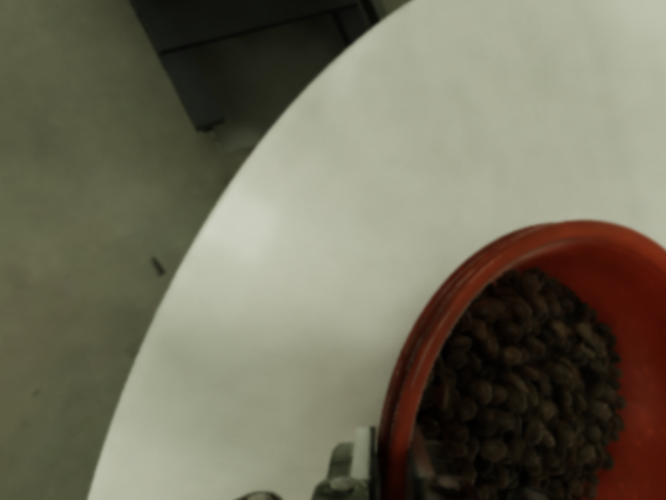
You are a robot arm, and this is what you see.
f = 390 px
Pixel x=7, y=213 is less than 130 cm from camera, true? Write 1 for yes and 0 for no. 1
Estimate the true distance between pixel x=347, y=14 and pixel x=92, y=148. Measure in cm. 63.7 cm
What is the distance between the camera and pixel x=151, y=208 (cm)? 88.1 cm
How much more distant than pixel x=359, y=185 is pixel x=347, y=14 (cm)? 72.5 cm
